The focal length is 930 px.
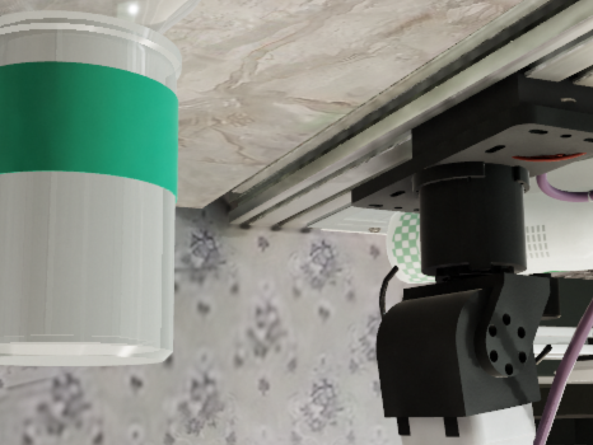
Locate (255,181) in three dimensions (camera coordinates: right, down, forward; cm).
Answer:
(-3.4, -3.4, 76.4)

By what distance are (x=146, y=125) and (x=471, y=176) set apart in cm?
40.5

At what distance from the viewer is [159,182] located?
0.485 ft

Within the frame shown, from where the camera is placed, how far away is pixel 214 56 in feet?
1.46

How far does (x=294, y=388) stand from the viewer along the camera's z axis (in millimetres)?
835

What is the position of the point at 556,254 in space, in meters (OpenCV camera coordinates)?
(0.190, 0.024, 0.679)

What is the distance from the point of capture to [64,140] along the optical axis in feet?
0.46

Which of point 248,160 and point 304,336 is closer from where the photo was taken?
point 248,160

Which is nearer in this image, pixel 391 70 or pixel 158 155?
pixel 158 155

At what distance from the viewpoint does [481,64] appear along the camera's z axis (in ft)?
1.58

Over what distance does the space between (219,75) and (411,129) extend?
0.15 meters

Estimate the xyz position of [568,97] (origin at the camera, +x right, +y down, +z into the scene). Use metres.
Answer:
(0.142, -0.066, 0.488)

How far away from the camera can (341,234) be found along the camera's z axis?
883 mm

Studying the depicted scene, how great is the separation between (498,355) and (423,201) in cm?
10.8

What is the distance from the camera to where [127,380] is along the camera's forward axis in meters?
0.78

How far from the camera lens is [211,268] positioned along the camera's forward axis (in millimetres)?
826

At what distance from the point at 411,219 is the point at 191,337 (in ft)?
0.72

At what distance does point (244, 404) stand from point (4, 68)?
0.69 meters

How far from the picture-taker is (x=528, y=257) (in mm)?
689

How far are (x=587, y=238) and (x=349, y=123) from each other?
196mm

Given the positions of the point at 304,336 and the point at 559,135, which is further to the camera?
the point at 304,336

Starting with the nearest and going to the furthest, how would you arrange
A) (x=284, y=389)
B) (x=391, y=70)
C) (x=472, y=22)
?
(x=472, y=22), (x=391, y=70), (x=284, y=389)

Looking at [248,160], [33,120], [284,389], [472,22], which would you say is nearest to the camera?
[33,120]
